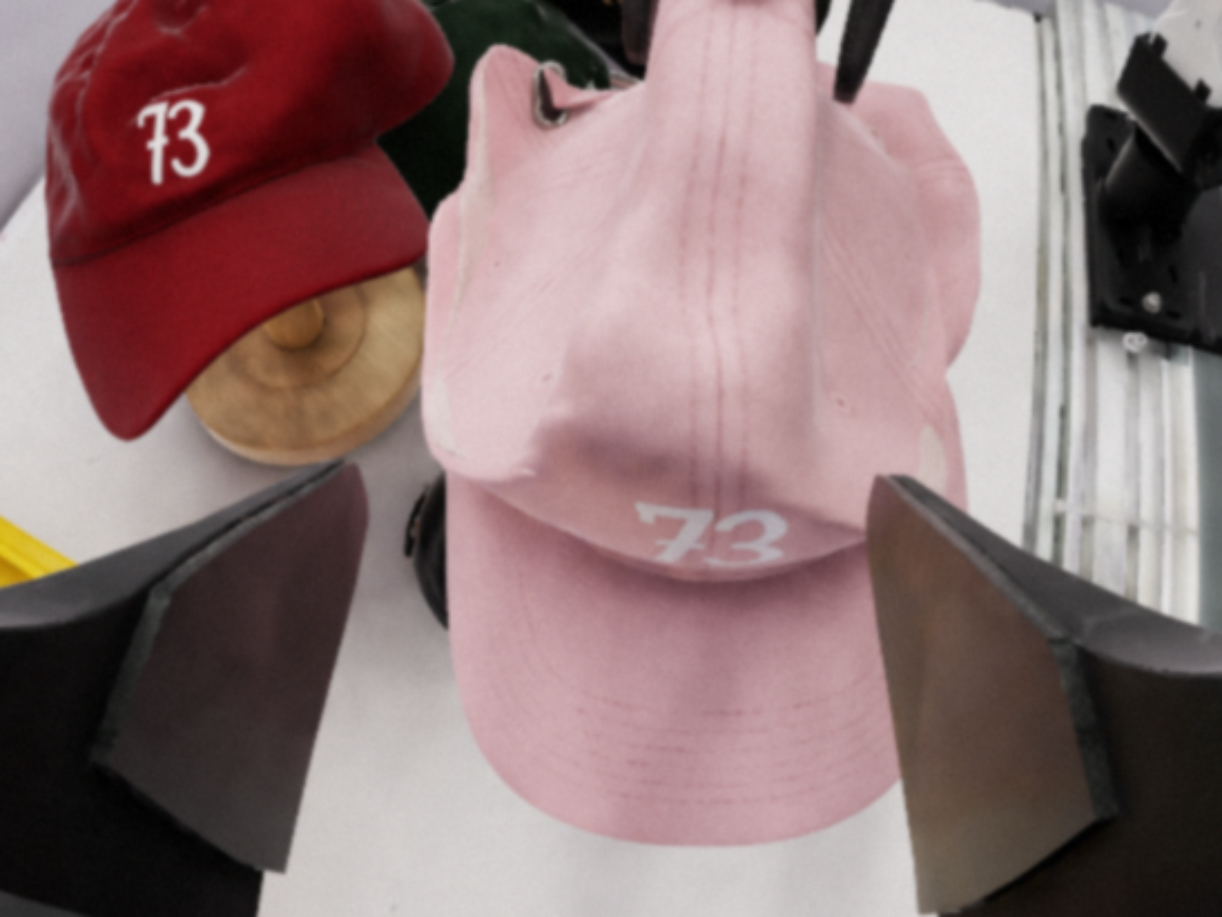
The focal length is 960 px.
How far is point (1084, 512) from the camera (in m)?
0.51
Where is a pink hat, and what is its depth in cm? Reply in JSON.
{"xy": [614, 570], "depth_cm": 19.2}
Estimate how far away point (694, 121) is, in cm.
13.9
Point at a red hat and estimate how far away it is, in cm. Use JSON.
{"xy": [172, 90], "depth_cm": 34.1}
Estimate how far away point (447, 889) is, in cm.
39.9
